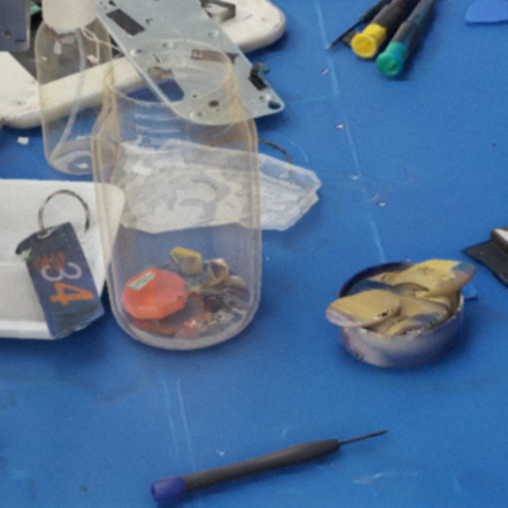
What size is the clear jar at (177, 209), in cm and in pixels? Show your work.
Physical size ≈ 15.0 cm
Edge pixels: (168, 39), (186, 349)
Apparent size = √((186 − 168)² + (349 − 39)²) = 311 px
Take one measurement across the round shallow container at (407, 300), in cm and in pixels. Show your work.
Physical size ≈ 6.8 cm
Edge pixels: (333, 322), (464, 285)
Apparent size = √((464 − 333)² + (322 − 285)²) = 136 px
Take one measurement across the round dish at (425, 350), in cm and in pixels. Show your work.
Physical size ≈ 5.6 cm
Edge pixels: (350, 354), (462, 320)
Apparent size = √((462 − 350)² + (354 − 320)²) = 117 px
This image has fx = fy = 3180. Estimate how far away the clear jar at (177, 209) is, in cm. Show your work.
Distance = focal length × physical size / apparent size = 3180 × 15.0 / 311 = 153.4 cm
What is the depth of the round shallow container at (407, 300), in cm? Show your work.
Distance = focal length × physical size / apparent size = 3180 × 6.8 / 136 = 159.0 cm
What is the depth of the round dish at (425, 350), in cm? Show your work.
Distance = focal length × physical size / apparent size = 3180 × 5.6 / 117 = 152.2 cm
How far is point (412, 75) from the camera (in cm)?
174.7
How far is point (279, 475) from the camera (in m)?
1.463
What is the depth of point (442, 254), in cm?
160.2
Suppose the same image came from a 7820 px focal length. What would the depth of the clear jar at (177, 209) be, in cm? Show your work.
Distance = focal length × physical size / apparent size = 7820 × 15.0 / 311 = 377.2 cm
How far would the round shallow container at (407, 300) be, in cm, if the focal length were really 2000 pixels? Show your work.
Distance = focal length × physical size / apparent size = 2000 × 6.8 / 136 = 100.0 cm
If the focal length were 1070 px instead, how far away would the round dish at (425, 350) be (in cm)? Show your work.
Distance = focal length × physical size / apparent size = 1070 × 5.6 / 117 = 51.2 cm
